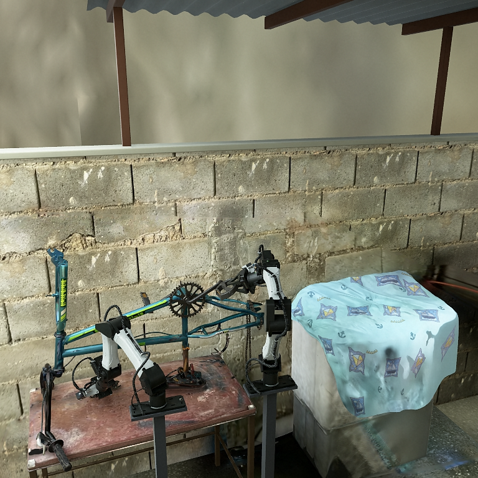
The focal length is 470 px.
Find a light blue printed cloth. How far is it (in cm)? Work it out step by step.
Position in the image: (397, 315)
Opposite edges: (368, 274), (389, 411)
Size in the image = sqrt((389 - 368)^2 + (411 - 274)^2) = 139 px
Real size ≈ 76.6 cm
Depth = focal length * real size / size in the image = 470 * 76.6 / 139 = 259.0 cm
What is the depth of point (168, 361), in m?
2.547
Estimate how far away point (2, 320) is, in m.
2.182
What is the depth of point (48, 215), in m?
2.123
